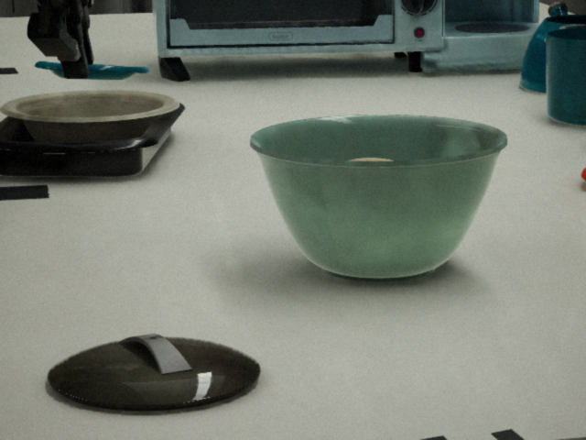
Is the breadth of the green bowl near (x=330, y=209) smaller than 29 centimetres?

Yes.

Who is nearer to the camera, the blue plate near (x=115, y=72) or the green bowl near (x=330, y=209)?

The green bowl.

